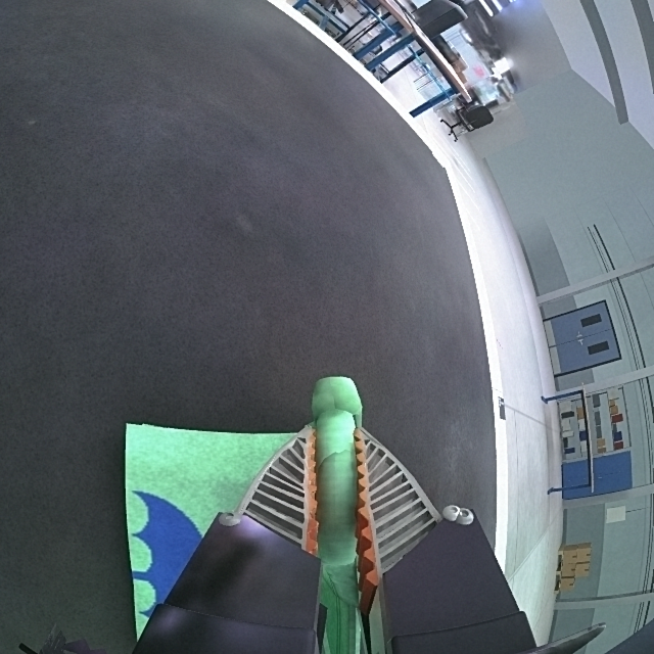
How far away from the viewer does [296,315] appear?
0.24m

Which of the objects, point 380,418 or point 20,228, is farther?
point 380,418

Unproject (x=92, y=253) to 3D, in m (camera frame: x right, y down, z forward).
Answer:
(-0.129, -0.040, 0.142)

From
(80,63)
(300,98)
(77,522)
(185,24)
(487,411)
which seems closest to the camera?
(77,522)

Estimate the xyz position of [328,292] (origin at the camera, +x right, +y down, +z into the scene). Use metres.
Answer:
(0.001, -0.029, 0.274)

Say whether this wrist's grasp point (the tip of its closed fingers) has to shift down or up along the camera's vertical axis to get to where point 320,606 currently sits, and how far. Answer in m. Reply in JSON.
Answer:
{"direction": "down", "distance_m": 0.022}

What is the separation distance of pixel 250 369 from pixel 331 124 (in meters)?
0.36

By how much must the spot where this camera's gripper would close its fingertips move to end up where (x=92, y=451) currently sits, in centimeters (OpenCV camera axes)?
(-11.6, 2.2, 2.4)

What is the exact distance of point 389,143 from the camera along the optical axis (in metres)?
0.52

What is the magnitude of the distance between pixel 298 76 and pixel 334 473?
49.2cm

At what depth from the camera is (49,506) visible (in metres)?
0.09

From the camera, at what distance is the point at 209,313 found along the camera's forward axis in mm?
189

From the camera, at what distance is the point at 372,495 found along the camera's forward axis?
0.07m

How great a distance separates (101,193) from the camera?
0.495ft

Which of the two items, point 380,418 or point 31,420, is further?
point 380,418

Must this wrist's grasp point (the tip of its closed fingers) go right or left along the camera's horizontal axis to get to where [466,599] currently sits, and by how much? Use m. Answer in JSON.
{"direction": "right", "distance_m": 0.020}

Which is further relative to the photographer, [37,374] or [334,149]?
[334,149]

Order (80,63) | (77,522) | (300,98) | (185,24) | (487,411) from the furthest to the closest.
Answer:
(487,411) > (300,98) > (185,24) > (80,63) > (77,522)

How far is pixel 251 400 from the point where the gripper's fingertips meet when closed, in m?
0.11

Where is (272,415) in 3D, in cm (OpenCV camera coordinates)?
(-3.5, 5.7, 20.1)

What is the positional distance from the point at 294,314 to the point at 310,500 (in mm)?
184

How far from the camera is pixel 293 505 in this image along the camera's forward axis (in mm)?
65

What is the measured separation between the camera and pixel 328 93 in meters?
0.41

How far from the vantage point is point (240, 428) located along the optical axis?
18.2 centimetres

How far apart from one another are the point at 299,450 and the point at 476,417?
44.3cm

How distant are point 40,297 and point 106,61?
0.703ft

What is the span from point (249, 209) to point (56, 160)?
0.15 m
